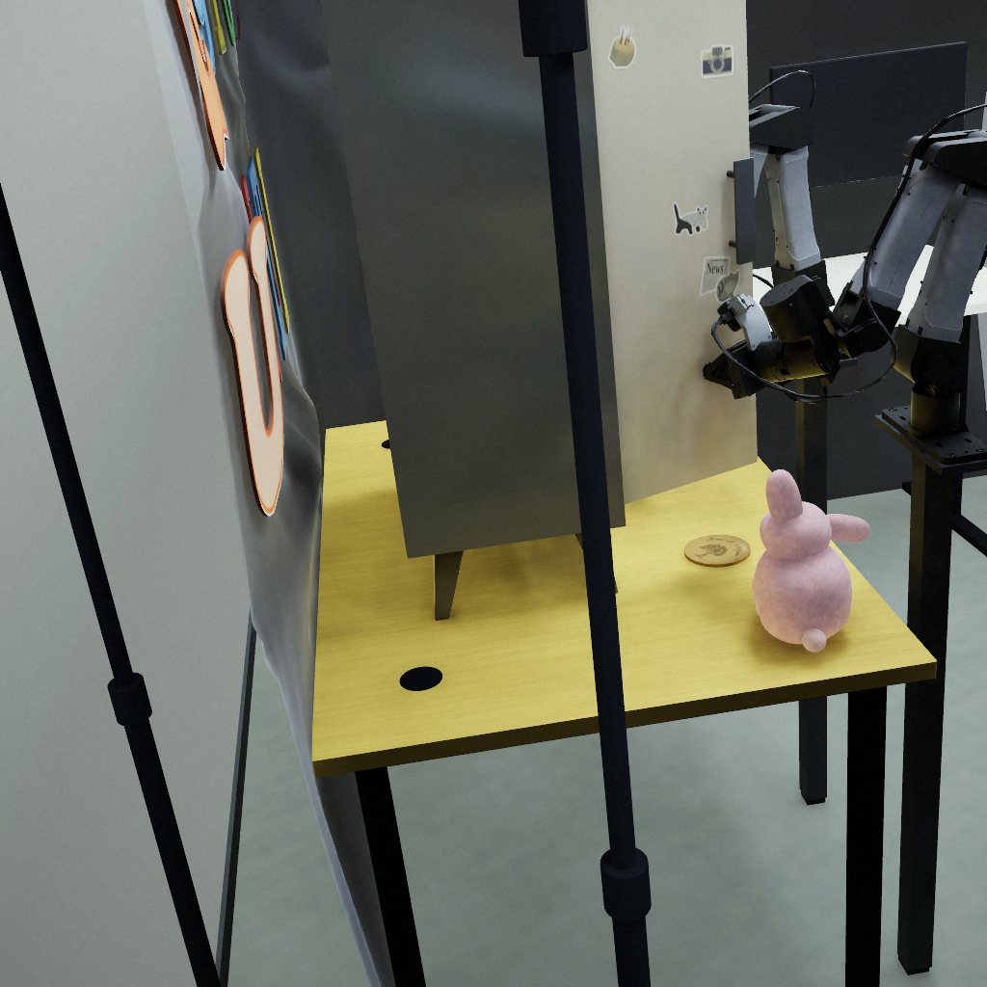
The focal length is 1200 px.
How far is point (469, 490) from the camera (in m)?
1.673
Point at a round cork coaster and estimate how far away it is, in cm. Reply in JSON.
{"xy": [716, 547], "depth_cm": 187.3}
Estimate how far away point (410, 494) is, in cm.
166.6
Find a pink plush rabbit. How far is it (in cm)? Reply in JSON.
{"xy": [793, 575], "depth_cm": 153.6}
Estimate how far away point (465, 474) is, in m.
1.663
